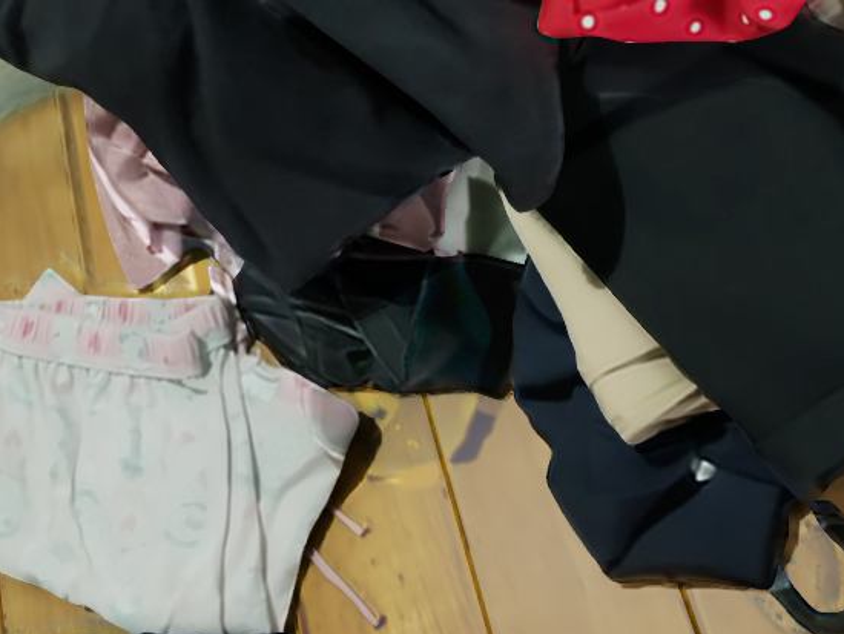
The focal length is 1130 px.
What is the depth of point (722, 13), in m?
0.420
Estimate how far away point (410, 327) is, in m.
0.614
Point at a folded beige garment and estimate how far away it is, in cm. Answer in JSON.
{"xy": [626, 372], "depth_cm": 49.9}
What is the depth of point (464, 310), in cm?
60.0
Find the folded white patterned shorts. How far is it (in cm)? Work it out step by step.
Location: (143, 521)
Edges: (145, 297), (152, 632)
Apparent size = √((152 - 145)² + (632 - 297)²) = 335 px
Real size ≈ 19.4 cm
Distance = focal length · real size / apparent size = 1130 · 19.4 / 335 = 65.4 cm
